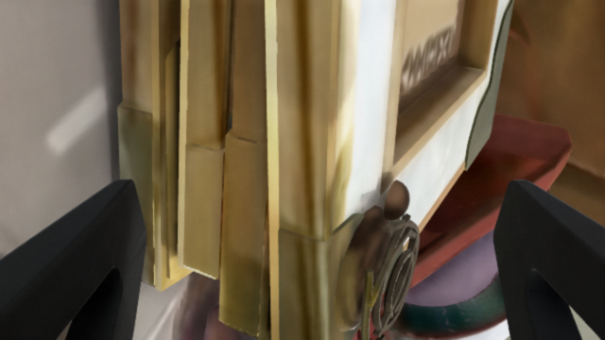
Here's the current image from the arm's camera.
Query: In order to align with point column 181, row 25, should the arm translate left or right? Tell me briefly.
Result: Left.
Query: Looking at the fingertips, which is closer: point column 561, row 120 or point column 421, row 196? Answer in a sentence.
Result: Point column 421, row 196 is closer.
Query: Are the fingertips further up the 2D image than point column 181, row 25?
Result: No.
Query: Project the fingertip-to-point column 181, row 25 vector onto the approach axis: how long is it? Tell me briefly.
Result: 6.5 centimeters more.
